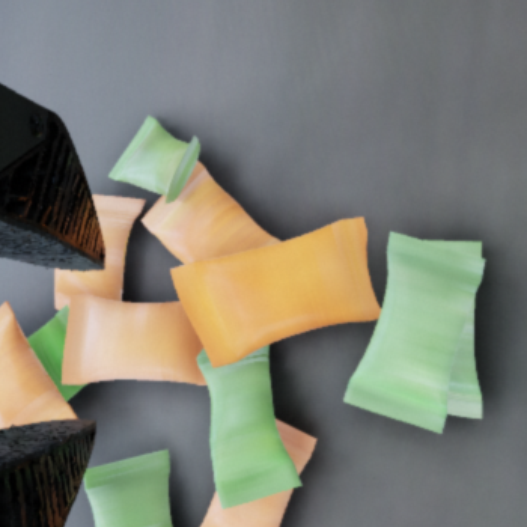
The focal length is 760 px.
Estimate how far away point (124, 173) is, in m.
0.245
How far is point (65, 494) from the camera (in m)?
0.166
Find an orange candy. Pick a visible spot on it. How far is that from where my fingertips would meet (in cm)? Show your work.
Where the fingertips would meet: pixel (86, 344), depth ≈ 20.1 cm
Orange candy: pixel (131, 354), depth ≈ 22.9 cm
Forward = object depth - fingertip depth = 22.9 - 20.1 = 2.8 cm
Right of the fingertips ≈ 0.5 cm
Down from the fingertips ≈ 0.7 cm
Total distance = √(forward² + right² + down²) = √(2.8² + 0.5² + 0.7²) = 2.9 cm
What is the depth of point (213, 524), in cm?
21.8
